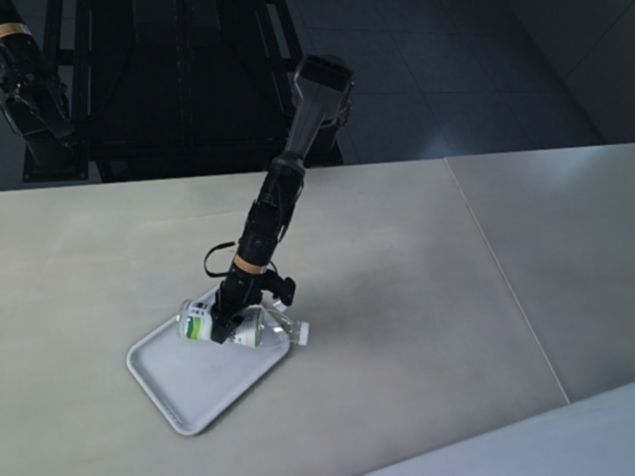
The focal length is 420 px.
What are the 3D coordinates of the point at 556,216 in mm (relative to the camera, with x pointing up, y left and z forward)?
(62, -689, 1200)

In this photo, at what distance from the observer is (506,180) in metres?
1.228

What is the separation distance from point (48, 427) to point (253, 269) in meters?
0.430

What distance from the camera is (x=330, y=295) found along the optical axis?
919 mm

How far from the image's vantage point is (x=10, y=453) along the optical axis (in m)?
0.655

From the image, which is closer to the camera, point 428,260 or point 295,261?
point 295,261

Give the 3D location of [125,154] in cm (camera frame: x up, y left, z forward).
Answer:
(20.4, 46.7, 101.1)

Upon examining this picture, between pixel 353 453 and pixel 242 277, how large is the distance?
39.7 centimetres

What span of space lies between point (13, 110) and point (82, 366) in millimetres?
481

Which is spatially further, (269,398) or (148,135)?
(148,135)

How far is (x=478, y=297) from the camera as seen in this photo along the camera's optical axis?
3.300 ft

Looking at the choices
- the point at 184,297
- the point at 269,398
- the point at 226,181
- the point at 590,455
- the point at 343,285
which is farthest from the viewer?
the point at 226,181

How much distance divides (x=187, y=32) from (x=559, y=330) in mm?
1056

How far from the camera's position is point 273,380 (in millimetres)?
801

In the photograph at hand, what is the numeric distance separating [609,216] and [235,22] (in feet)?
4.303

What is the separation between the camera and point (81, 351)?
0.750 m

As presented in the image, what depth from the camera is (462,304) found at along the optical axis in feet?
3.229

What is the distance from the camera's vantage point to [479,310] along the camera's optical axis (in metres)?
0.987

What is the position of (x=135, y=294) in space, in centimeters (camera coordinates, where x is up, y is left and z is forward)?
(-11.1, 36.1, 82.3)

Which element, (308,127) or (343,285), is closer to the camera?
(308,127)

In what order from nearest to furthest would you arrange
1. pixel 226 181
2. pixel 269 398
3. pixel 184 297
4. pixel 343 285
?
1. pixel 269 398
2. pixel 184 297
3. pixel 343 285
4. pixel 226 181

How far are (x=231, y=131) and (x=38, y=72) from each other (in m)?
0.560

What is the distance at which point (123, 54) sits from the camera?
1160mm
